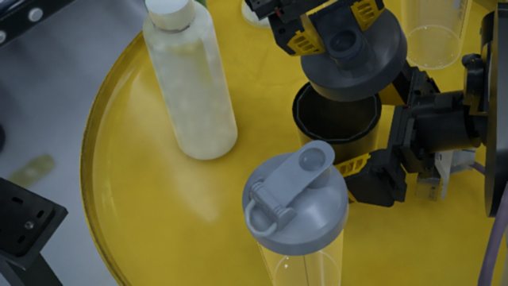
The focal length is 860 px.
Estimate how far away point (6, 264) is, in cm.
105.4
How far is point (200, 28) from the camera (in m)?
0.833
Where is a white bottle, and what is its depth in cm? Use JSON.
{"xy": [198, 89], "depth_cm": 88.1}
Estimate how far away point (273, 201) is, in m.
0.717
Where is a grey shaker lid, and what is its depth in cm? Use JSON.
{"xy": [277, 214], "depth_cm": 71.1}
